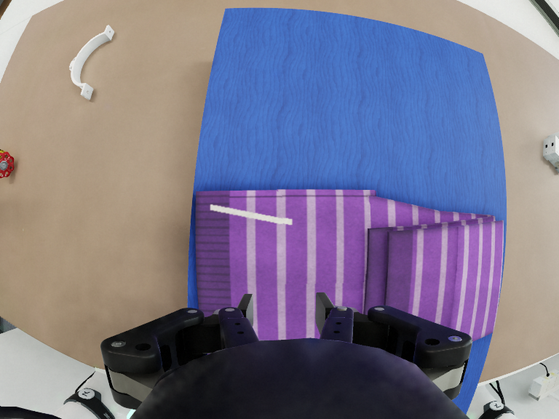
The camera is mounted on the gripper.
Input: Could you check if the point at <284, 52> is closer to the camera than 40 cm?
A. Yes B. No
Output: A. Yes
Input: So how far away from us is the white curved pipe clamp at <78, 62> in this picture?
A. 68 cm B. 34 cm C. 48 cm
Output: B. 34 cm
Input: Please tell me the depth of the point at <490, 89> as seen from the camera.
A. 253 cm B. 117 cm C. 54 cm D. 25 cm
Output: D. 25 cm
